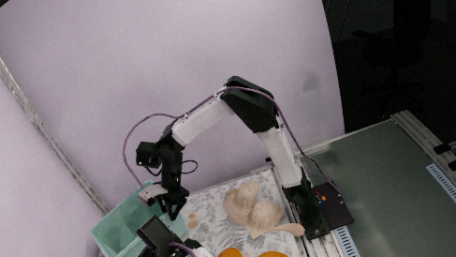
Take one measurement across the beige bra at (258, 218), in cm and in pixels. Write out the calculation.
True size ≈ 12.1 cm
Opposite edges: (247, 230), (275, 202)
Size in the image = √((275 - 247)² + (230 - 202)²) = 40 px
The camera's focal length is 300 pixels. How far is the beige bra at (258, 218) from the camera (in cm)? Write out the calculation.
Depth = focal length · true size / size in the image = 300 · 12.1 / 40 = 90.8 cm
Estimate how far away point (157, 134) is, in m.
1.037
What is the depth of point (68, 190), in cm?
104.8
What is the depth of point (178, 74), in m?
0.907
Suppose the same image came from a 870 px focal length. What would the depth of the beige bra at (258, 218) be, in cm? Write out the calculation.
Depth = focal length · true size / size in the image = 870 · 12.1 / 40 = 263.2 cm
